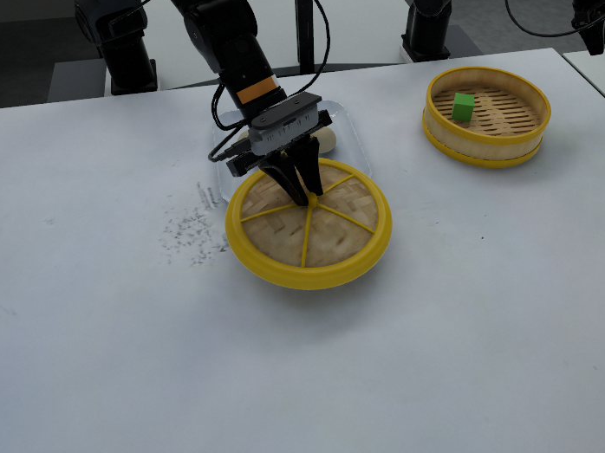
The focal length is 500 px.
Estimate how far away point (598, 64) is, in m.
1.094
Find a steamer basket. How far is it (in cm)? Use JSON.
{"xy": [521, 104], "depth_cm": 91.1}
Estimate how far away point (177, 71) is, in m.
1.018
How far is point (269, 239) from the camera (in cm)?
60.6
